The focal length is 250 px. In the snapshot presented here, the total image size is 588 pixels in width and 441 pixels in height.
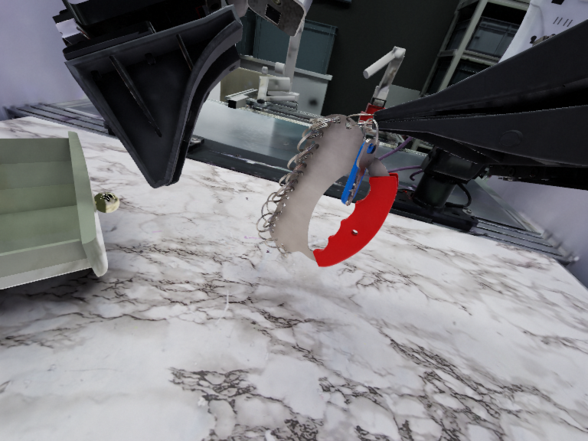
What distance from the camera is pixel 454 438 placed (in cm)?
20.2

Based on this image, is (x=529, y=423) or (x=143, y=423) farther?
(x=529, y=423)

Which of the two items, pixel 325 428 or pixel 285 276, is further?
pixel 285 276

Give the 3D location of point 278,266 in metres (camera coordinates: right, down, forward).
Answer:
(-0.020, 0.058, 0.321)

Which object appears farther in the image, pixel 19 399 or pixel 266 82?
pixel 266 82

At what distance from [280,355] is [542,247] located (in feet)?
1.99

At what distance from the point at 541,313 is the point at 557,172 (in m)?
0.34

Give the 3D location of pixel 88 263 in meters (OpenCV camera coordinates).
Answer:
(-0.167, 0.035, 0.206)

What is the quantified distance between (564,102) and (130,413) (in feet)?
1.01

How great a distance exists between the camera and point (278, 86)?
943 millimetres

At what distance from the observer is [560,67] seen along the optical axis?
0.10 meters

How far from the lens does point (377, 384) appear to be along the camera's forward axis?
0.23 metres

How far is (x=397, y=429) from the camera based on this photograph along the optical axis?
0.20m

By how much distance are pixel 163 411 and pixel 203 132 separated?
63.4cm

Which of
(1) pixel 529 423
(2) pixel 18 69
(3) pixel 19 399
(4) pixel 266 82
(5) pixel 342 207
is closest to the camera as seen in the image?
(3) pixel 19 399

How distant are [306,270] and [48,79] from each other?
786 millimetres

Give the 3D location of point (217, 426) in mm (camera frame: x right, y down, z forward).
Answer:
(-54, 145, 179)

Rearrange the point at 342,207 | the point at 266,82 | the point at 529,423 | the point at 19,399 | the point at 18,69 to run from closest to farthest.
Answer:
the point at 19,399 → the point at 529,423 → the point at 342,207 → the point at 18,69 → the point at 266,82

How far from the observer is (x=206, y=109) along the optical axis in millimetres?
863

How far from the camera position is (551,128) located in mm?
100

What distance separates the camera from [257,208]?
422 millimetres

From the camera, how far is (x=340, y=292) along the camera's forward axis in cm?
30.6

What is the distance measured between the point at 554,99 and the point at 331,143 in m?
0.12
